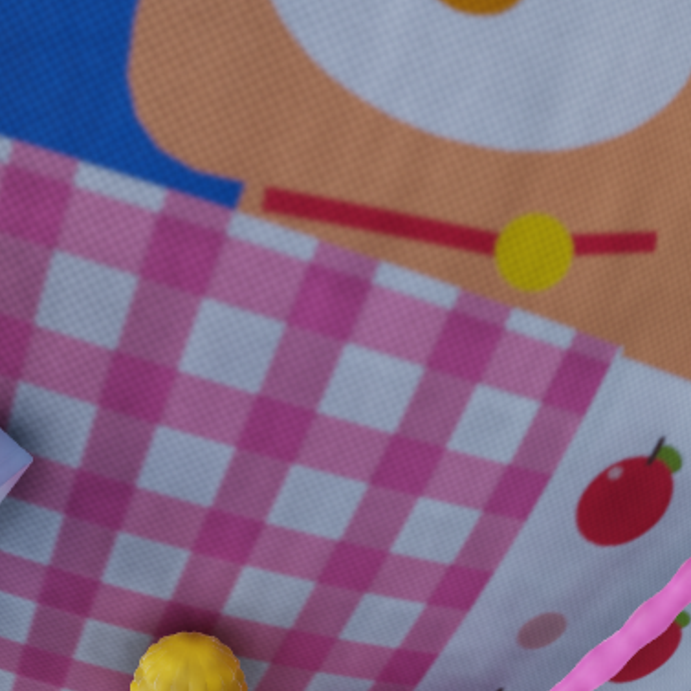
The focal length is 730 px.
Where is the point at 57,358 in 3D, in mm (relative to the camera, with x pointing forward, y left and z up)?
(134, 56, -3)

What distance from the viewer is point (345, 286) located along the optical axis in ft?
0.456

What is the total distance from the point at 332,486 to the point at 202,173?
0.072m

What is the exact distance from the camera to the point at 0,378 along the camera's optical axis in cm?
13.4

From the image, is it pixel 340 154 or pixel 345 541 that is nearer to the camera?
pixel 340 154

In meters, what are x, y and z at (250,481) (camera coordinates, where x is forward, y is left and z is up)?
(0.151, 0.020, -0.029)

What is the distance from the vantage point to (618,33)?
0.424 ft

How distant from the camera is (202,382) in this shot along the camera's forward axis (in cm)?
14.1

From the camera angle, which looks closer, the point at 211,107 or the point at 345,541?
the point at 211,107

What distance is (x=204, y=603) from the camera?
0.532ft

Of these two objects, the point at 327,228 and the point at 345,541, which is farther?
the point at 345,541

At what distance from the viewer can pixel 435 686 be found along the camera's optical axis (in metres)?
0.186

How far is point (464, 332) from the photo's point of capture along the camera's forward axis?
0.147 metres

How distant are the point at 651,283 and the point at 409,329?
0.185 ft

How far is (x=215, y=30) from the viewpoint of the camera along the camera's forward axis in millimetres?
116

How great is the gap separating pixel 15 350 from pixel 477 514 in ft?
0.353
